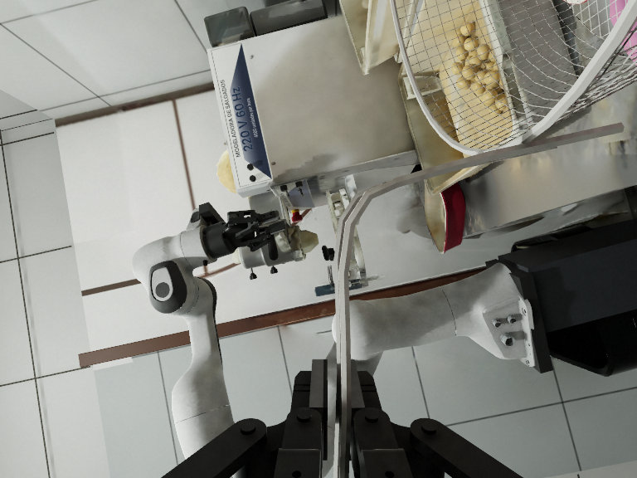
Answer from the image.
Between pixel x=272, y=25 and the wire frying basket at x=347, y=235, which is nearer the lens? The wire frying basket at x=347, y=235.
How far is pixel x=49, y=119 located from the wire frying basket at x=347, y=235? Around 2.01 m.
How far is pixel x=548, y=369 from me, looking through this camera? Around 0.84 m.
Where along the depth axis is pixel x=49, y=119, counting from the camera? Around 1.73 m.
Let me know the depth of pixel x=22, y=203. Around 1.70 m.
